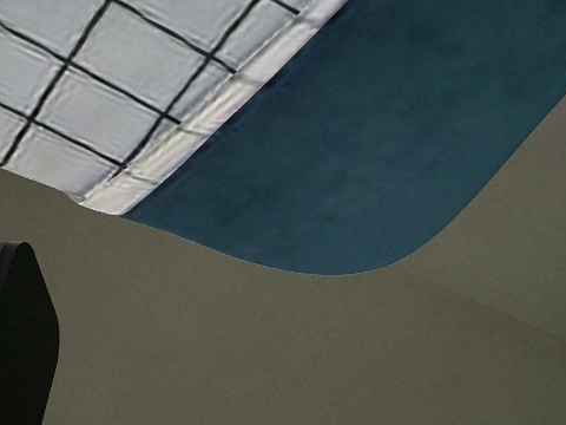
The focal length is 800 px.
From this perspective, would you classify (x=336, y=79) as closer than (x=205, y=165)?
Yes

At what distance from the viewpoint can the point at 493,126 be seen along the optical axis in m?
0.365

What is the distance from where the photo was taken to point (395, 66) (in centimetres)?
34.3

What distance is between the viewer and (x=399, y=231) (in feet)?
1.355

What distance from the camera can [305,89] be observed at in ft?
1.153

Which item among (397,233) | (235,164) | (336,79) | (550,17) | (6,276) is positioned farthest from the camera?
(397,233)

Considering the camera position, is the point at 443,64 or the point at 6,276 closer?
the point at 6,276

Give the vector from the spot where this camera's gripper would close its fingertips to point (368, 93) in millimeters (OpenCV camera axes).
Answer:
(32, -61, 252)

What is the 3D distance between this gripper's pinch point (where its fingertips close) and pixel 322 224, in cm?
30.9

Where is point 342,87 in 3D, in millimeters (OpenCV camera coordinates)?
(26, -54, 351)

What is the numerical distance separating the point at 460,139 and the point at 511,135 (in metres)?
0.023

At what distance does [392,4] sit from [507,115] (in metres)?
0.080

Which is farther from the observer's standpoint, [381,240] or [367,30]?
[381,240]

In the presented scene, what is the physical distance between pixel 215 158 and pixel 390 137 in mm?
83

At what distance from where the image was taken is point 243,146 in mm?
374

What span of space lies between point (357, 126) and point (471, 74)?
0.181 feet

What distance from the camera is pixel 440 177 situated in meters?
0.387

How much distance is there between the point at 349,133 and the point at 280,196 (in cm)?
5.1

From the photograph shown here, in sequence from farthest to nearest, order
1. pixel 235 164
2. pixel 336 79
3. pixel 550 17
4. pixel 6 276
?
1. pixel 235 164
2. pixel 336 79
3. pixel 550 17
4. pixel 6 276

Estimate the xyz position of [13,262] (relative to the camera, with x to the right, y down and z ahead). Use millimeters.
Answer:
(-30, 6, 90)

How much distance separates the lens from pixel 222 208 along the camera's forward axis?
15.83 inches

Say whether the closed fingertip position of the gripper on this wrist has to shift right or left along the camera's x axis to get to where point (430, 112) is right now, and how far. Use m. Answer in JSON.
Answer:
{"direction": "right", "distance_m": 0.061}

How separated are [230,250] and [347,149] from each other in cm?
9.0

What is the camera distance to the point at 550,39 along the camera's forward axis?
33.3 cm

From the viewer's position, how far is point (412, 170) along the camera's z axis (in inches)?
15.10

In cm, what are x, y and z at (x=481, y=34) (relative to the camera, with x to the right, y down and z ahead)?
(8.3, -7.4, 33.2)
